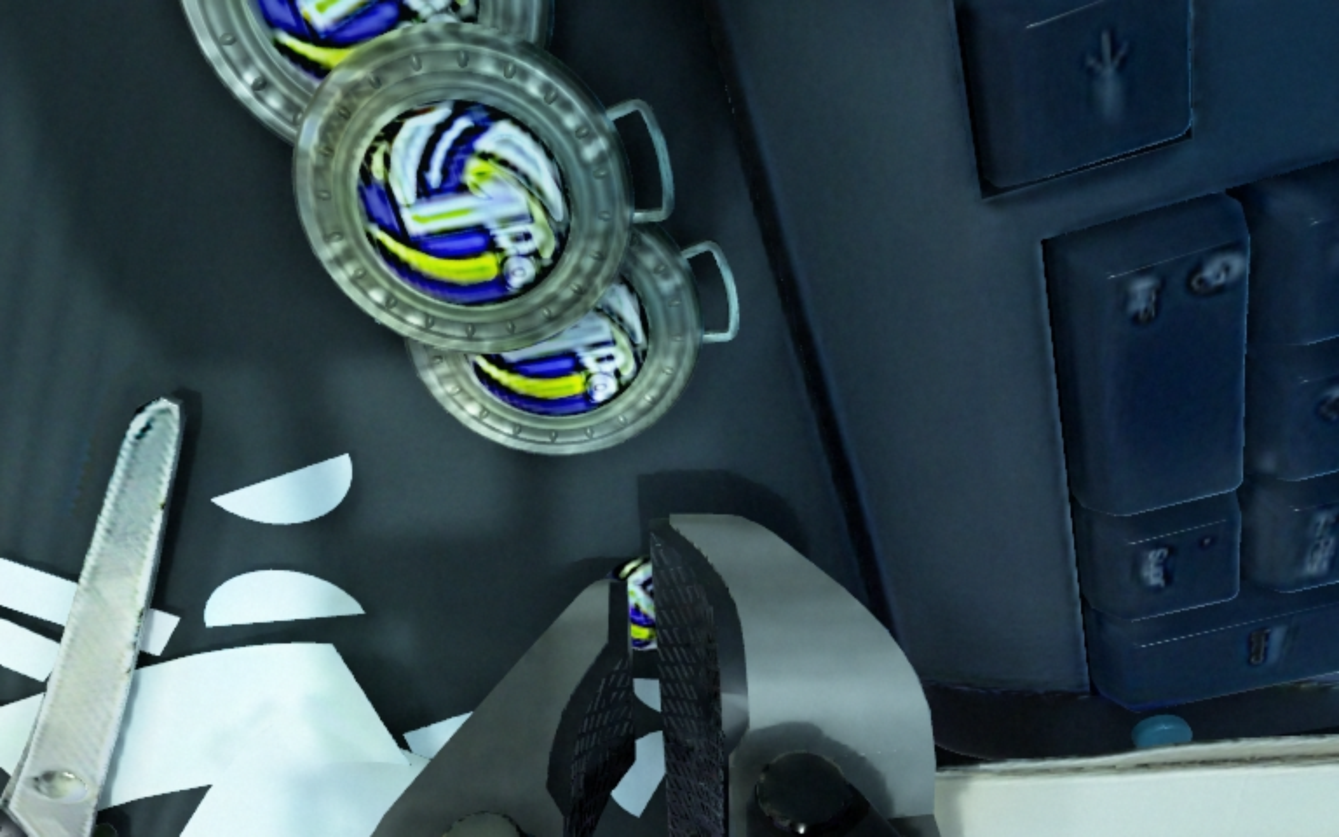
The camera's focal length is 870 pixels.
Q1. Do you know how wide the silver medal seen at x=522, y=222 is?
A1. 3.6 cm

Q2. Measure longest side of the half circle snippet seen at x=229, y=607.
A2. 1.9 cm

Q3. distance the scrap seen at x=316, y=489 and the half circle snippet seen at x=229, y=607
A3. 2.6 cm

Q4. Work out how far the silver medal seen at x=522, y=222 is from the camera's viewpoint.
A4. 9.5 cm

